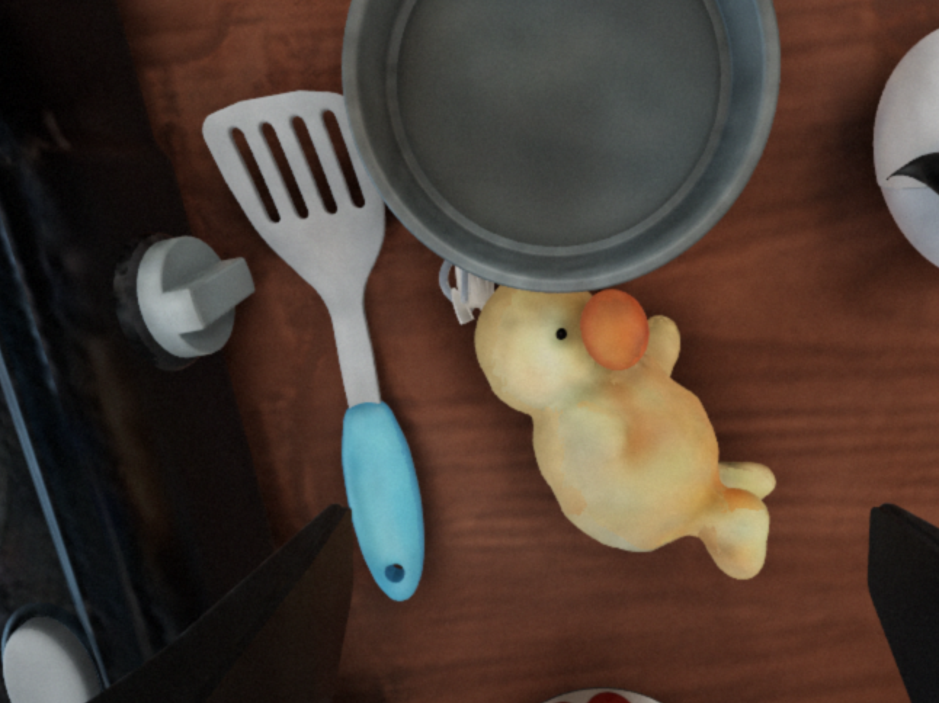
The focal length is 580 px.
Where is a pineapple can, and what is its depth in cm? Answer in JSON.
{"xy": [577, 102], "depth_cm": 9.4}
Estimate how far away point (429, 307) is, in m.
0.150
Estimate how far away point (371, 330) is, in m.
0.151
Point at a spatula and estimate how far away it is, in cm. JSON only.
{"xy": [381, 472], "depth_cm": 14.8}
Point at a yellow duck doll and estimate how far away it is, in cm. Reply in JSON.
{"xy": [609, 374], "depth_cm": 12.5}
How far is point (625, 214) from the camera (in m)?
0.097
